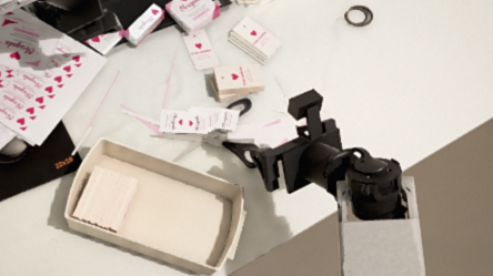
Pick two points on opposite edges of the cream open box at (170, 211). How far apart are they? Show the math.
Actual size ≈ 27.2 cm
Edges: (74, 178), (239, 235)
Size in pixels = √((239 - 74)² + (235 - 178)²) = 175 px
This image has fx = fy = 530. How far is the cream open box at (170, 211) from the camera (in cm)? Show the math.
Distance = focal length · actual size / size in pixels = 530 · 27.2 / 175 = 82.4 cm
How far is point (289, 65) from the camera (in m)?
1.039
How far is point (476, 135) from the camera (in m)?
2.006
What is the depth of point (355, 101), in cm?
103.3
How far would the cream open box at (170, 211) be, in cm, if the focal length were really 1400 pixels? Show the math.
Distance = focal length · actual size / size in pixels = 1400 · 27.2 / 175 = 217.6 cm
